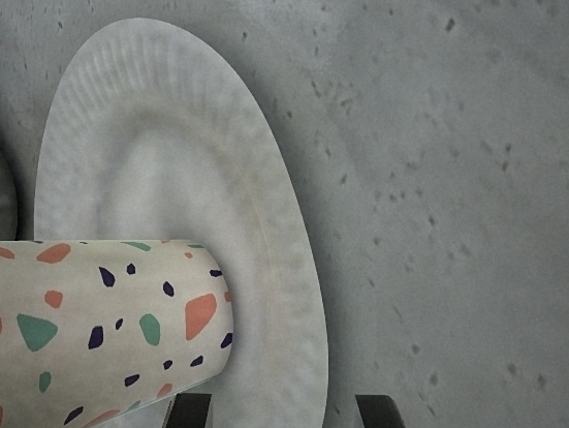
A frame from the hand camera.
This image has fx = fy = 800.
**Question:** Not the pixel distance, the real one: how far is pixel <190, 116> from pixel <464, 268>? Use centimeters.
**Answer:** about 13.5 centimeters

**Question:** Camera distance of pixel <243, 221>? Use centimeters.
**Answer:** about 30.5 centimeters

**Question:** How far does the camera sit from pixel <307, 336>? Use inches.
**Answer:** about 10.6 inches

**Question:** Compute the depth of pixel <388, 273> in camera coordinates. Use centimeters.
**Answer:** about 25.0 centimeters

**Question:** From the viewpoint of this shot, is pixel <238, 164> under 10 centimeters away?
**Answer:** no

